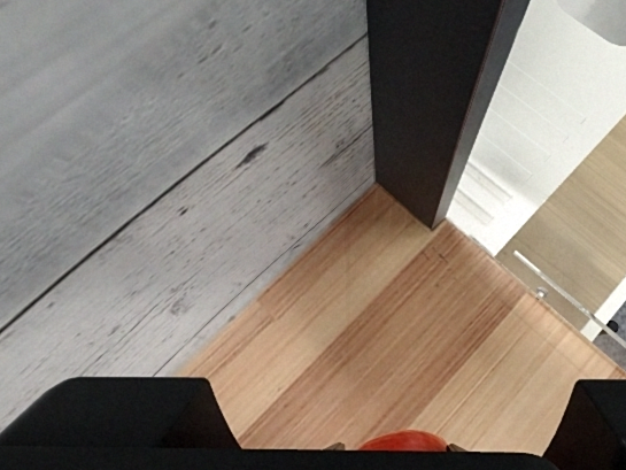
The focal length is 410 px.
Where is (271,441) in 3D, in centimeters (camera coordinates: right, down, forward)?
(-1.9, 11.0, 21.8)

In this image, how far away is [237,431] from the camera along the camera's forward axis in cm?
22.3

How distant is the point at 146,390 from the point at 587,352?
0.760 feet

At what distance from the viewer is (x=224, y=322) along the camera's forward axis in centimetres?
24.3

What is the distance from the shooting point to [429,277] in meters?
0.230

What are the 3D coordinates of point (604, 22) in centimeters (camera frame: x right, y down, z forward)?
(29.3, -21.1, 37.5)

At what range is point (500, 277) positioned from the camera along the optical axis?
223 millimetres

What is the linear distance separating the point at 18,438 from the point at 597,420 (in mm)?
61

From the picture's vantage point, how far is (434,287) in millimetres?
228

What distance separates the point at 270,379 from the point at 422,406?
8.4cm

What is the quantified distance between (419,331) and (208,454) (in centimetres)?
19.8

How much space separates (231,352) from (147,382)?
0.628 ft

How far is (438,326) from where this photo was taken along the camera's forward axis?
220mm

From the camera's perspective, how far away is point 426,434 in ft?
0.457

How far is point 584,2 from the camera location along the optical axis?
349mm

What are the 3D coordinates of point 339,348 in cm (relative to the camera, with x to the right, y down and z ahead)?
(1.7, 6.4, 22.7)

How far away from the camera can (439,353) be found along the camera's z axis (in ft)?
0.708
